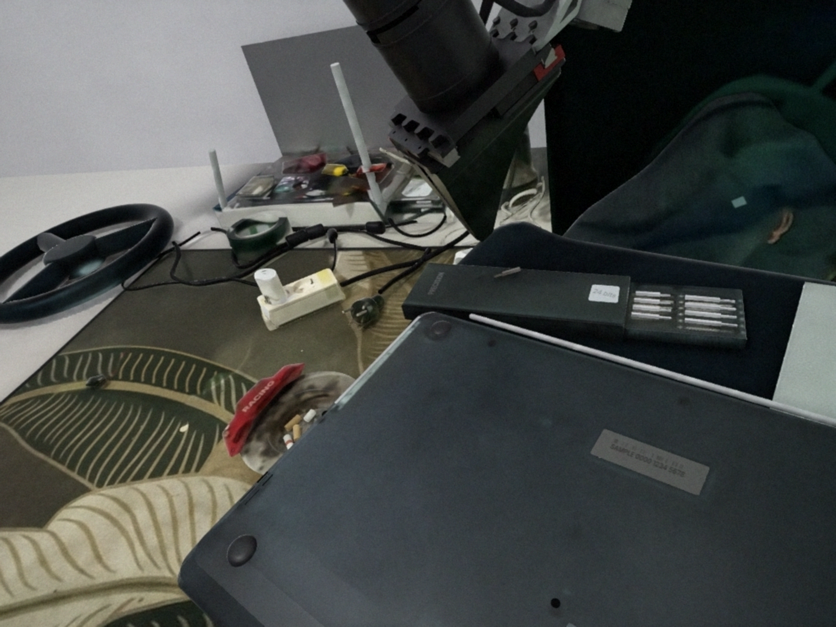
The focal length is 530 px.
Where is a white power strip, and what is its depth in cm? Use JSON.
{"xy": [302, 303], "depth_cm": 77.5}
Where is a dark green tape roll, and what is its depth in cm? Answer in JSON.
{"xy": [256, 231], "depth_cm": 103.2}
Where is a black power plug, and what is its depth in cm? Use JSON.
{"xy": [368, 310], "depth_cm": 72.1}
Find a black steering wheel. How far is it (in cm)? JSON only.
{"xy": [73, 251], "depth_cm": 105.0}
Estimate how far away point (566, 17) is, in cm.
29.1
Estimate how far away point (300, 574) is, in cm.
23.9
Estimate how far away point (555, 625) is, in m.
0.201
